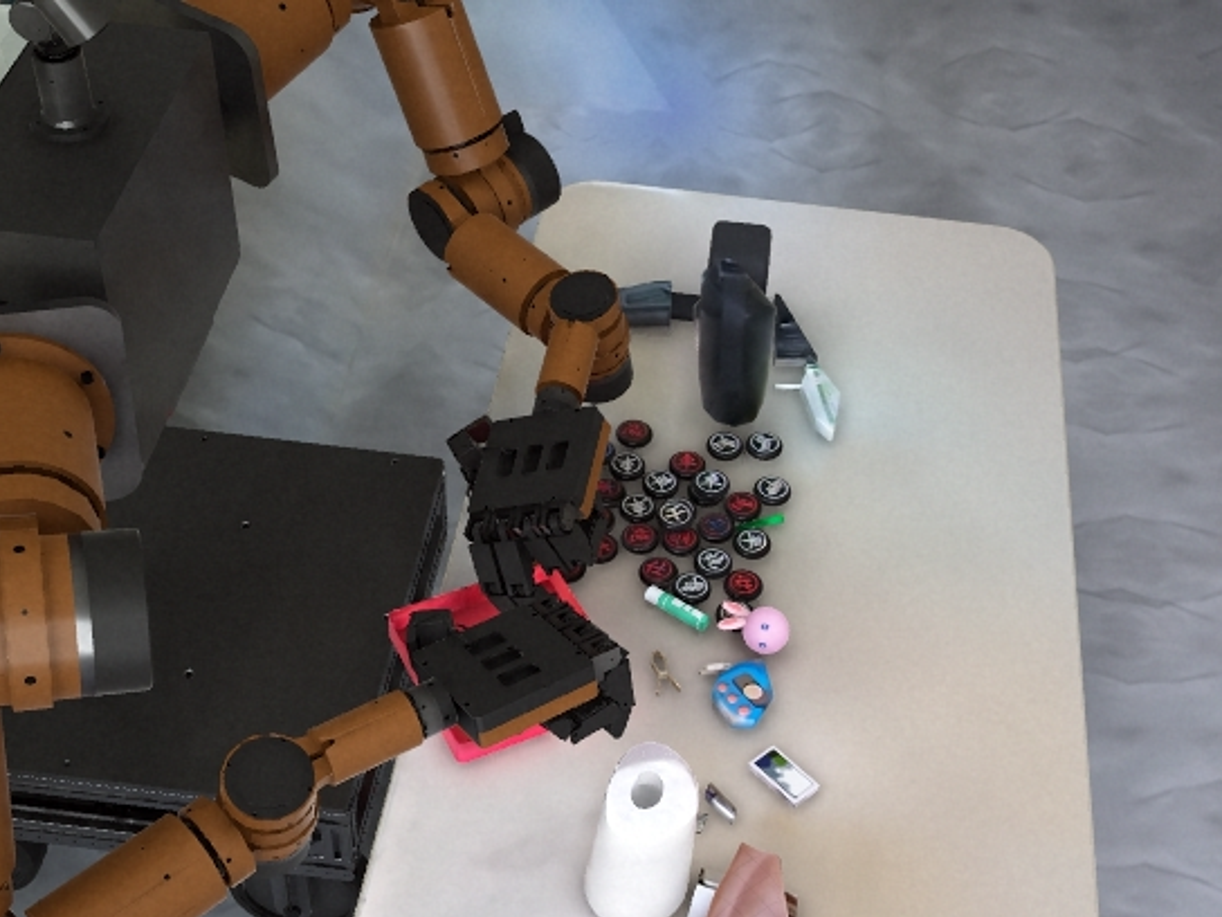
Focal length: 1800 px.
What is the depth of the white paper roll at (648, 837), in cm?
170.7
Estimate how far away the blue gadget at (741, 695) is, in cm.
195.5
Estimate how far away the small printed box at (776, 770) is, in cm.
191.1
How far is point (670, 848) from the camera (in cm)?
165.4
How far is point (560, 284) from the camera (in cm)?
193.7
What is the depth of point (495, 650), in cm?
157.1
